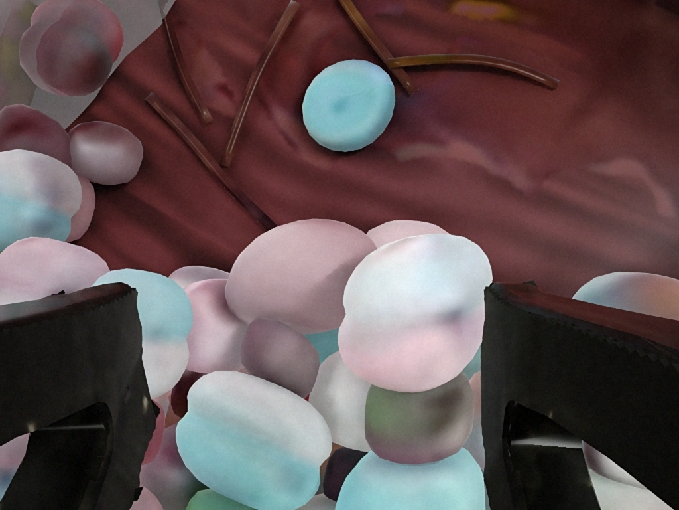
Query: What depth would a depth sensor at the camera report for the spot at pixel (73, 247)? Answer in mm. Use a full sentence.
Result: Measured from the camera, the spot at pixel (73, 247) is 164 millimeters away.
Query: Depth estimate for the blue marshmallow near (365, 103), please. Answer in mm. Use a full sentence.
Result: The blue marshmallow near (365, 103) sits 207 millimeters from the camera.
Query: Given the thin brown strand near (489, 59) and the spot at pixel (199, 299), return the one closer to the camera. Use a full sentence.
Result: Of the spot at pixel (199, 299) and the thin brown strand near (489, 59), the one nearer the lens is the spot at pixel (199, 299).
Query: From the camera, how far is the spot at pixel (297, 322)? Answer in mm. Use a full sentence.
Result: The estimated depth of the spot at pixel (297, 322) from the camera is 152 millimeters.
